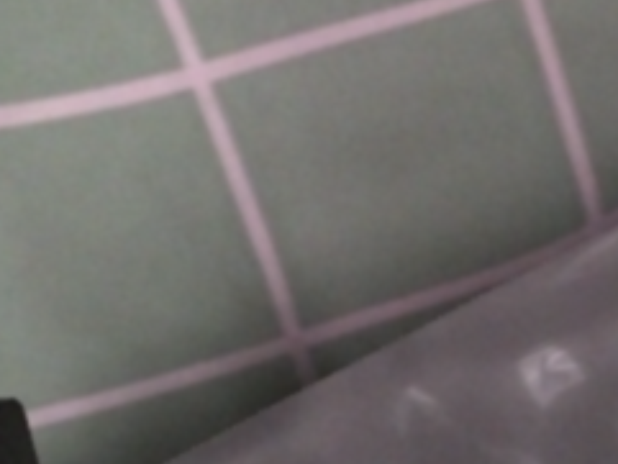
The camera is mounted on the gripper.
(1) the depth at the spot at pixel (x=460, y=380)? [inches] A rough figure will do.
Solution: 7 inches
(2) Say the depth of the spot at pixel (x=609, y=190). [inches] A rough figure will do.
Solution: 8 inches
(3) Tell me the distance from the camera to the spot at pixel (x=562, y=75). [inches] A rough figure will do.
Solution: 7 inches
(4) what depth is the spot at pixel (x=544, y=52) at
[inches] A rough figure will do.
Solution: 7 inches
